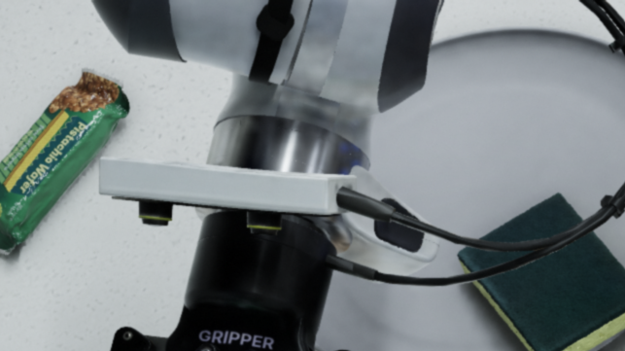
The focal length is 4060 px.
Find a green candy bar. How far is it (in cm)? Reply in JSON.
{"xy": [92, 117], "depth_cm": 247.9}
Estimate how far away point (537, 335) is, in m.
2.279
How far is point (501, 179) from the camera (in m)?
2.391
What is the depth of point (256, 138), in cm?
216.9
